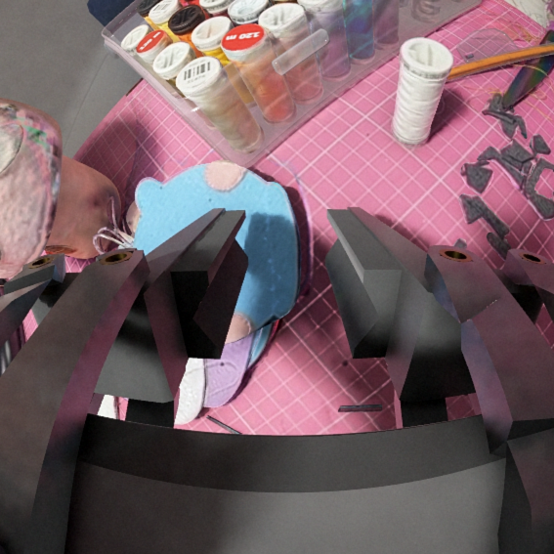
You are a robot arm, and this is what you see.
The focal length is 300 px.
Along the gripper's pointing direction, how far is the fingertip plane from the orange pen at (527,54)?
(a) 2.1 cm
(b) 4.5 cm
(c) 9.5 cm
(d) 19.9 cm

b

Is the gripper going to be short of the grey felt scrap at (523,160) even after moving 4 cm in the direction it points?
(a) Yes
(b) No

b

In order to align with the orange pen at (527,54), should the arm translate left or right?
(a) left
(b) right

b

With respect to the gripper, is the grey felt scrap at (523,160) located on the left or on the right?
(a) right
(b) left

a

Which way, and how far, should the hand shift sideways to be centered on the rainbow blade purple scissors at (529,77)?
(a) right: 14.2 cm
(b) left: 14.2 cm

a

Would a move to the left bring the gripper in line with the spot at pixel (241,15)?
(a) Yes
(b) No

a

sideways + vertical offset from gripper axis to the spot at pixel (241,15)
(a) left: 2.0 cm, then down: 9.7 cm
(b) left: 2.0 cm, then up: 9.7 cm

b

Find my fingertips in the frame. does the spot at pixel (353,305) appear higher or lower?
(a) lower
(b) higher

a

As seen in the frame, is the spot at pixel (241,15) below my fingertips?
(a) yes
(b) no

b

